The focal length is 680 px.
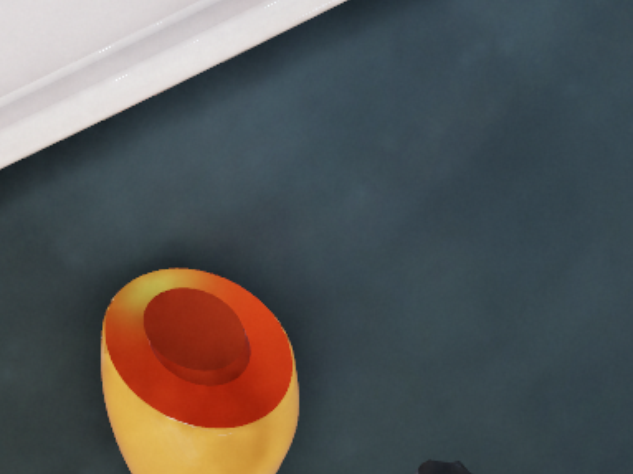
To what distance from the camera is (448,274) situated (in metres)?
0.152

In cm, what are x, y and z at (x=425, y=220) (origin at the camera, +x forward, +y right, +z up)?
(15.0, 2.2, 0.4)

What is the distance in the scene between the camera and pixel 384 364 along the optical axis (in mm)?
152

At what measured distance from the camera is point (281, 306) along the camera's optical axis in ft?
0.482

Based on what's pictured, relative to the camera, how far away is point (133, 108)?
0.448ft

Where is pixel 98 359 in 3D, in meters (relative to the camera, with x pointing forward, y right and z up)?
(0.141, -0.047, -0.026)

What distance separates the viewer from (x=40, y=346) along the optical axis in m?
0.139

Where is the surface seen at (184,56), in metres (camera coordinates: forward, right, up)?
(0.124, -0.025, 0.034)

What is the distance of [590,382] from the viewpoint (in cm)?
16.1

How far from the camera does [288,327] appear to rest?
0.148 metres

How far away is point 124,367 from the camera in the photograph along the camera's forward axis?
114mm

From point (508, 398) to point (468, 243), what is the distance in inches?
1.38

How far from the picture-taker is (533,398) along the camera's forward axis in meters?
0.159
